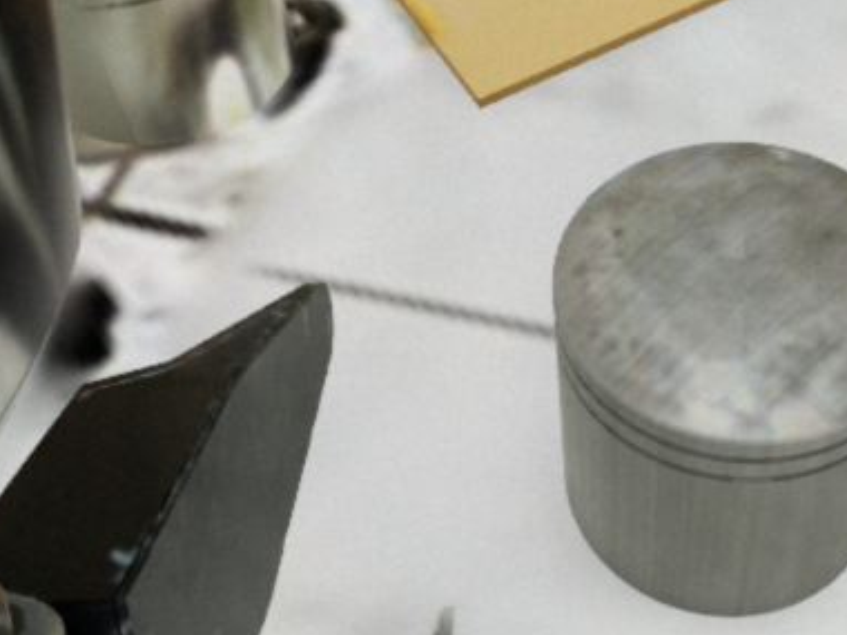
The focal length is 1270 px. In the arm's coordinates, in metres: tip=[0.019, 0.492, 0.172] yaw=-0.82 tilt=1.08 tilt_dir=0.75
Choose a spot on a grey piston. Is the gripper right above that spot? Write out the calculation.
Grey piston: at (729, 473)
Where the gripper would land: (659, 631)
Gap right in the image ≈ 0.008 m
Gap up in the image ≈ 0.002 m
Image right, in the arm's axes = (cos(yaw), sin(yaw)) = (cos(-0.82), sin(-0.82)) = (0.682, -0.731)
Image up, in the arm's axes = (-sin(yaw), cos(yaw)) = (0.731, 0.682)
Move = gap right × image right + gap up × image up = 0.008 × (0.682, -0.731) + 0.002 × (0.731, 0.682) = (0.007, -0.004) m
New position = tip + move = (0.019, 0.492) + (0.007, -0.004) = (0.026, 0.488) m
Distance to move = √(0.007² + (-0.004)²) = 0.008 m
Lined up (within 0.02 m)? 0.008 < 0.02, so yes
